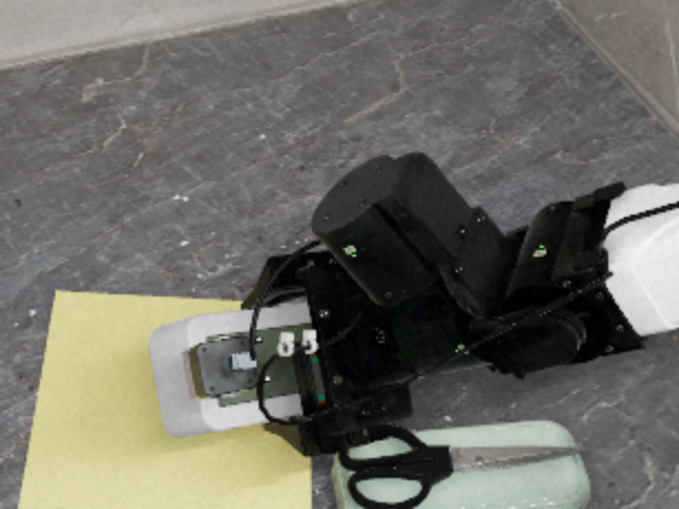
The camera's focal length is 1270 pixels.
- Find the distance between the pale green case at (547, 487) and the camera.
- roughly 0.883 m
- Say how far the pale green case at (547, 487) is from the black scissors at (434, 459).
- roughly 0.082 m
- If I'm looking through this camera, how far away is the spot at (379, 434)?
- roughly 0.809 m
